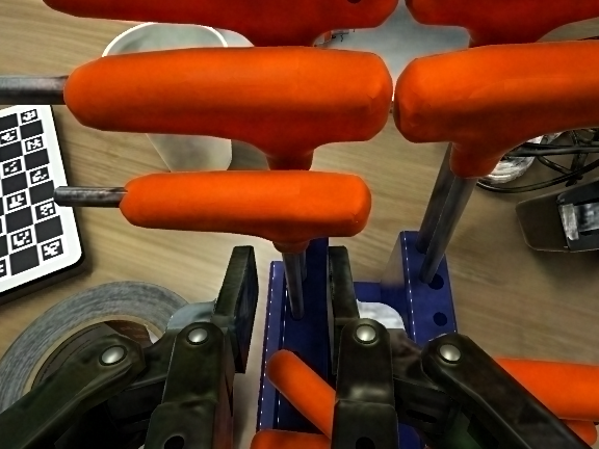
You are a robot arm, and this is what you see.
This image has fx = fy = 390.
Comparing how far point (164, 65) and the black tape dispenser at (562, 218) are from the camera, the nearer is point (164, 65).
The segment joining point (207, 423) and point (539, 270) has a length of 12.3 inches.
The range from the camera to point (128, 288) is 10.1 inches.
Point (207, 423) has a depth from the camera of 2.8 inches.
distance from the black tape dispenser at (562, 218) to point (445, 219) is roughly 5.7 inches
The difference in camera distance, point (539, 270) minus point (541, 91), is 8.1 inches.
